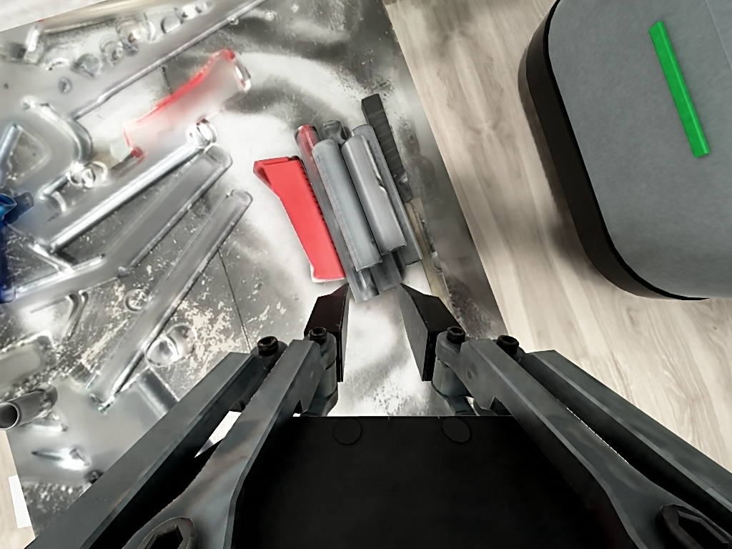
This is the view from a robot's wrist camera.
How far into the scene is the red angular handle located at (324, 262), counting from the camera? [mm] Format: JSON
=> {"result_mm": 192}
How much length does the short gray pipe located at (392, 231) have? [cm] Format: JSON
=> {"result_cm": 9.3}
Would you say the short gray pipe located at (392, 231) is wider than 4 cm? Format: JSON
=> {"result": false}
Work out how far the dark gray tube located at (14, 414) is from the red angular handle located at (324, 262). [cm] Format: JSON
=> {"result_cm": 28.5}
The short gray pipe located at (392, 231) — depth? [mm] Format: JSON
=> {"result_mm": 173}
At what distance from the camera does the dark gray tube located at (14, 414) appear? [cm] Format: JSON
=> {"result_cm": 19.0}
